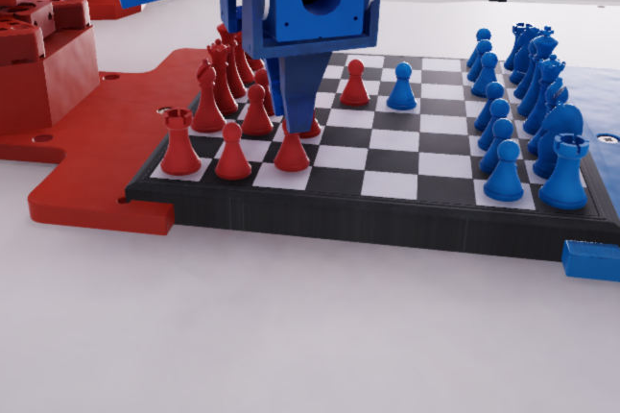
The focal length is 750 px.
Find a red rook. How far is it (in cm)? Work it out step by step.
Pixel: (178, 162)
Endpoints: (180, 107), (180, 175)
Size in pixels = 175 − 107 = 68 px
Real size ≈ 2.8 cm
Depth = focal length × real size ÷ size in pixels = 750 × 2.8 ÷ 68 = 30.9 cm
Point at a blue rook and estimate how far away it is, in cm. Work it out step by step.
Pixel: (555, 189)
Endpoints: (562, 209), (566, 133)
Size in pixels = √((566 − 562)² + (209 − 133)²) = 76 px
Real size ≈ 2.8 cm
Depth = focal length × real size ÷ size in pixels = 750 × 2.8 ÷ 76 = 27.6 cm
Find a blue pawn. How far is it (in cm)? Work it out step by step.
Pixel: (406, 101)
Endpoints: (401, 62), (401, 110)
Size in pixels = 110 − 62 = 48 px
Real size ≈ 2.3 cm
Depth = focal length × real size ÷ size in pixels = 750 × 2.3 ÷ 48 = 35.9 cm
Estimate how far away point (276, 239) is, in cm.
29.8
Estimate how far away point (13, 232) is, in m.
0.31
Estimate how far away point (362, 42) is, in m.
0.27
